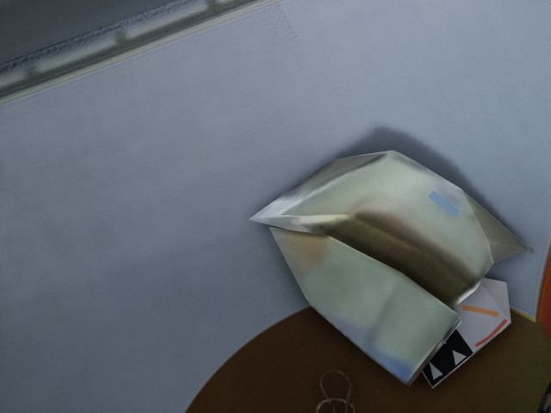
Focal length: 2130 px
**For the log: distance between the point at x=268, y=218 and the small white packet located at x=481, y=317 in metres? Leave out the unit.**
0.14

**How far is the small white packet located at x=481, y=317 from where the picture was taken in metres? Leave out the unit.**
1.28

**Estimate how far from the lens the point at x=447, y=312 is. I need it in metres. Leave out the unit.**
1.26

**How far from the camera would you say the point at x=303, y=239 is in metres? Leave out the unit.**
1.27

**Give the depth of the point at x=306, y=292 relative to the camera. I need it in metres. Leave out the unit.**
1.28

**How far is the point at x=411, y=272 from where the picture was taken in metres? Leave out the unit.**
1.28

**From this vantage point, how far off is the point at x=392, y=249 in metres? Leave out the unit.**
1.28

